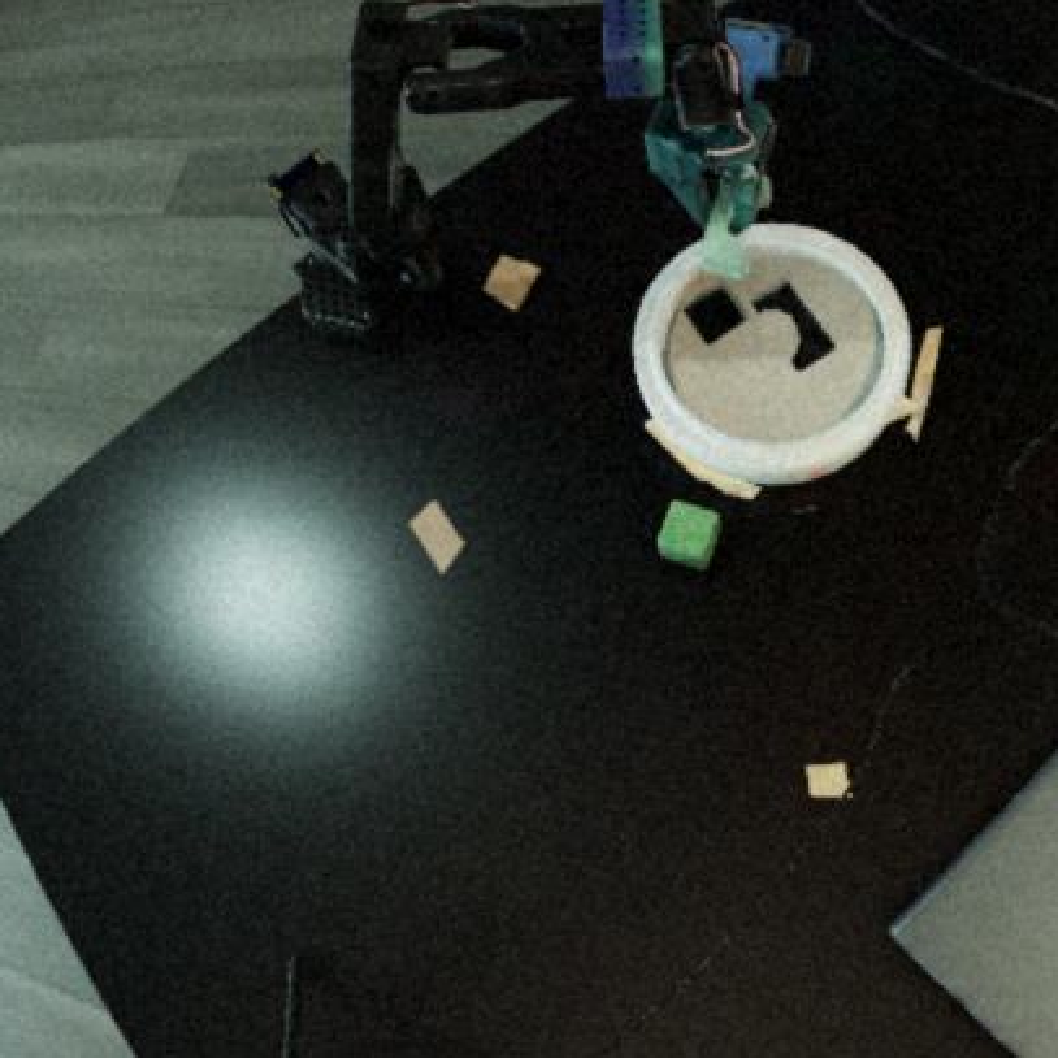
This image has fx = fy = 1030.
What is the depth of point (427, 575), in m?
0.639
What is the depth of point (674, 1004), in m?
0.520
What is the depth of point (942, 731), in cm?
56.7
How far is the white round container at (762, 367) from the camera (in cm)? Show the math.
Real span ≈ 17.5 cm
Edges: (634, 353), (912, 353)
Span in the image = 912 − 634 = 278 px
Depth = focal length × real span ÷ span in the image = 1030 × 17.5 ÷ 278 = 64.8 cm
